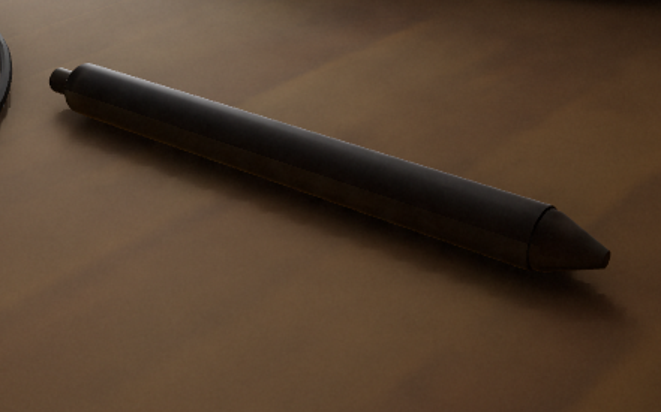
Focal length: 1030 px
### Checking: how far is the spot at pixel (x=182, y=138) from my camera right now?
21.9 cm

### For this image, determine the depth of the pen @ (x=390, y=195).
19.0 cm

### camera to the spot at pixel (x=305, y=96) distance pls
25.3 cm

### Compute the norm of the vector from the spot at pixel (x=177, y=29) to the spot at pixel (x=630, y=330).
17.6 cm

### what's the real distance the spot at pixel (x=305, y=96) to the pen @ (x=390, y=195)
7.0 cm

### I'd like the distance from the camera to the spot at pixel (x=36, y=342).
16.8 cm

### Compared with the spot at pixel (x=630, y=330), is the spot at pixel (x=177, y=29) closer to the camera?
no

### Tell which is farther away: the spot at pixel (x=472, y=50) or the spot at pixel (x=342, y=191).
the spot at pixel (x=472, y=50)

